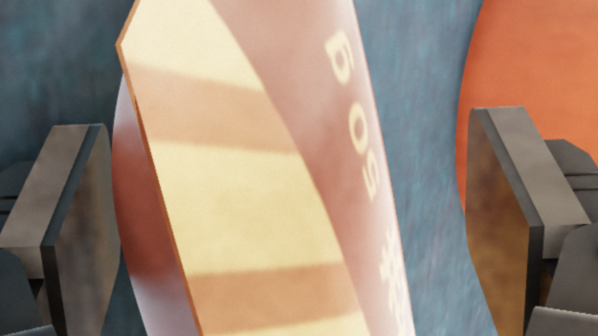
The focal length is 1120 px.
1. Camera-to-spot at pixel column 552, row 248 range?
0.121 m
2. What's the distance to the spot at pixel column 55, row 256 from the camera position?
0.120 m
3. depth of the spot at pixel column 286, row 235
0.140 m
4. I'd like the distance from the camera to the spot at pixel column 305, row 183.
0.146 m
